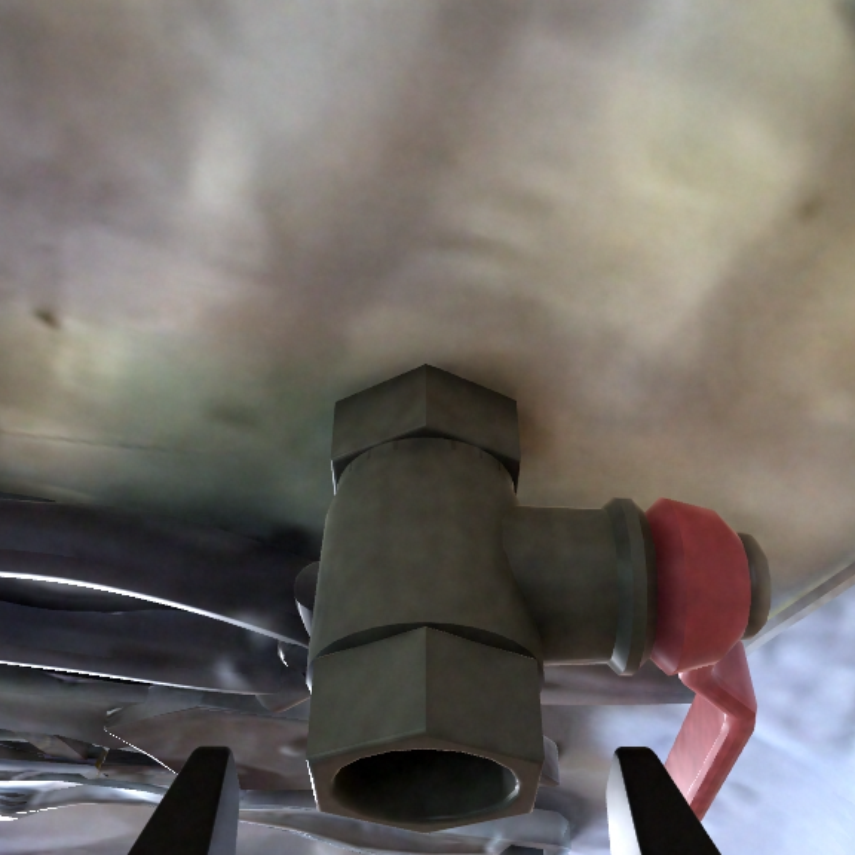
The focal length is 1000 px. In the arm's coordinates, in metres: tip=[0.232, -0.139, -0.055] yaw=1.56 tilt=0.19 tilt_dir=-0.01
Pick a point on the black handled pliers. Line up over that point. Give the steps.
Black handled pliers: pixel (227, 579)
Where the gripper would land: (422, 698)
Gap right in the picture ~ -0.031 m
Gap up in the picture ~ -0.024 m, after correcting for the viewing angle (in raw pixels, the point is above the landing spot)
Picture right, in the arm's axes = (cos(yaw), sin(yaw)) = (cos(1.56), sin(1.56)) = (0.011, 1.000)
Picture up, in the arm's axes = (-sin(yaw), cos(yaw)) = (-1.000, 0.011)
Move = gap right * picture right + gap up * picture up = -0.031 * (0.011, 1.000) + (-0.024) * (-1.000, 0.011) = (0.024, -0.031) m
Target = tip + move = (0.232, -0.139) + (0.024, -0.031) = (0.256, -0.170) m
Length of the move = sqrt(0.024**2 + (-0.031)**2) = 0.039 m
Lined up to begin with (within 0.02 m)? 0.039 >= 0.02, so no
